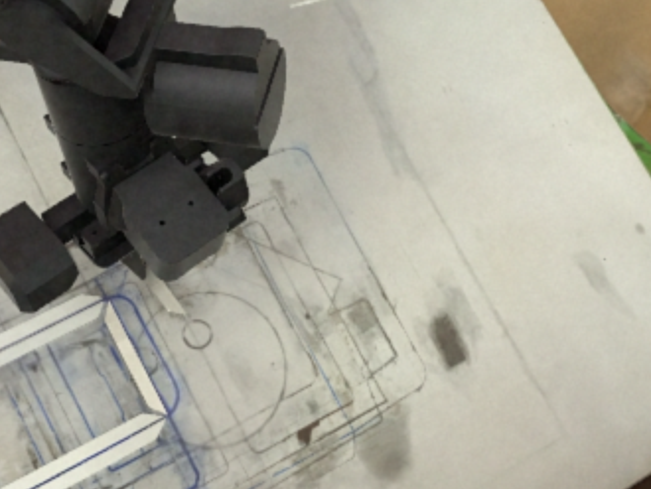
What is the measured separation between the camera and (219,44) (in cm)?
51.3

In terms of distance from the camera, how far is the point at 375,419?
2.516 ft

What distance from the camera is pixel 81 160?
577mm

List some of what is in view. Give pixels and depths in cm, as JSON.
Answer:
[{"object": "white strip", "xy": [113, 328], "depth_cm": 72.8}]

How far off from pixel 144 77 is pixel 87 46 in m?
0.039

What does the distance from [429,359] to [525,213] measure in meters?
0.146

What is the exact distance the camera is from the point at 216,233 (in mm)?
582

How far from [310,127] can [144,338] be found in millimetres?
208

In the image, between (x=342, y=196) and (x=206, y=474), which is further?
(x=342, y=196)

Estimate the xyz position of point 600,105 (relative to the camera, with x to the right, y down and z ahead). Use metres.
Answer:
(0.227, -0.116, 0.891)

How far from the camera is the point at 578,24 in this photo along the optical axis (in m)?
1.682

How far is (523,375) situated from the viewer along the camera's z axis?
80.8 centimetres

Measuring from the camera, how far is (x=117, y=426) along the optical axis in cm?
71.3

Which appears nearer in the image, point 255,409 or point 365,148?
point 255,409

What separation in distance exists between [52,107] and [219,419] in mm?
277

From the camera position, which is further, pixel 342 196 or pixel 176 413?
pixel 342 196

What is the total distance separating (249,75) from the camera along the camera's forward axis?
1.691ft

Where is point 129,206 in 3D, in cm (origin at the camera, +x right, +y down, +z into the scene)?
(-10.8, -2.1, 57.8)
